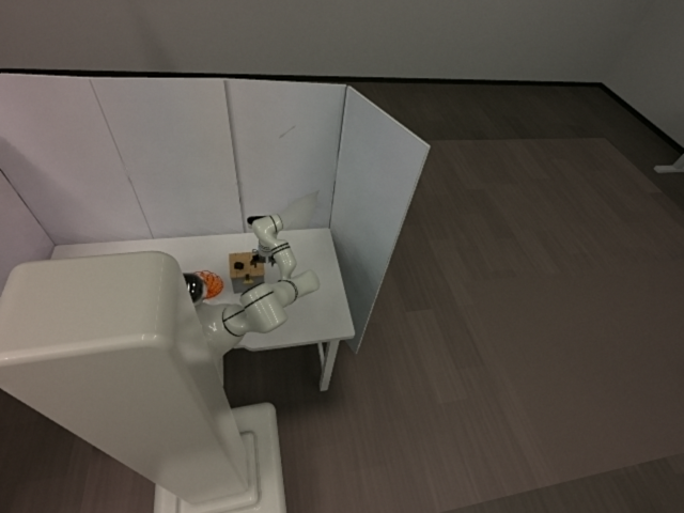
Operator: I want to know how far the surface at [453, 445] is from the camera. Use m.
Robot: 2.0
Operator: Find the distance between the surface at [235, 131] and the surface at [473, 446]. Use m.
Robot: 1.9
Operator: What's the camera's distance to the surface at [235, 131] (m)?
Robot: 1.4
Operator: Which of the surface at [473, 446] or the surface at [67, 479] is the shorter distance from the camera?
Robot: surface at [67, 479]
